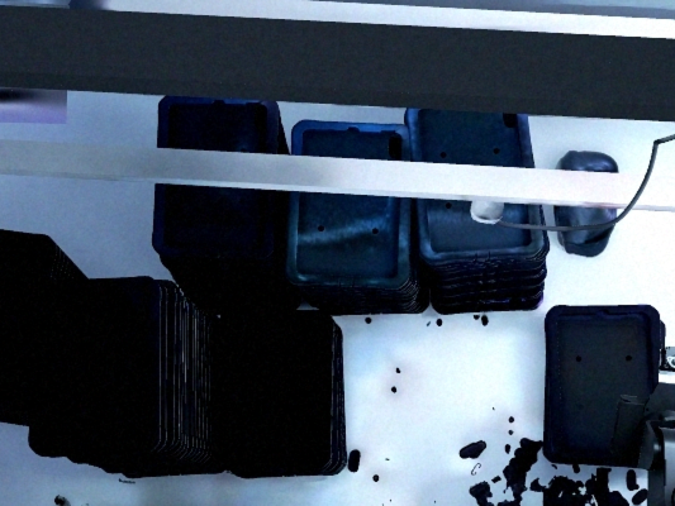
[request] Is it the black case at pixel (275, 387) or the long straight rail at pixel (594, 185) that's farther from the camera?
[reply] black case
[request] Quick check: how far is the long straight rail at pixel (594, 185) from the black case at pixel (275, 387), in metres? Leave out the unit.
[reply] 0.51
[request] How far into the scene is point (574, 251), counting from the camera, in metres? Leave out the unit.
[reply] 2.11
